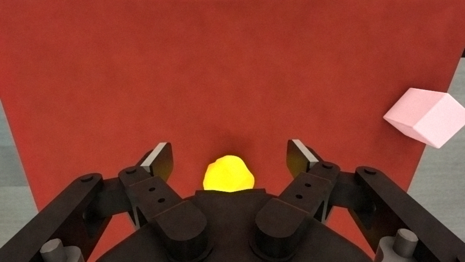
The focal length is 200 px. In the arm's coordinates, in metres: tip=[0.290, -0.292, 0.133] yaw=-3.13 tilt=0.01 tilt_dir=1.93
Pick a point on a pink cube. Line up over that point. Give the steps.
Pink cube: at (427, 119)
Spot straight below the gripper: (228, 111)
Offset right in the image ≈ 0.230 m
Offset up in the image ≈ -0.004 m
Image right, in the arm's axes = (cos(yaw), sin(yaw)) = (cos(-3.13), sin(-3.13)) = (-1.000, -0.012)
Image up, in the arm's axes = (-sin(yaw), cos(yaw)) = (0.012, -1.000)
Move = offset right · image right + offset up · image up = 0.230 · (-1.000, -0.012) + (-0.004) · (0.012, -1.000) = (-0.230, 0.001) m
Target = tip + move = (0.290, -0.292) + (-0.230, 0.001) = (0.060, -0.291) m
Length of the move = √((-0.230)² + 0.001²) = 0.230 m
Already lined up (within 0.02 m)? 0.230 ≥ 0.02, so no
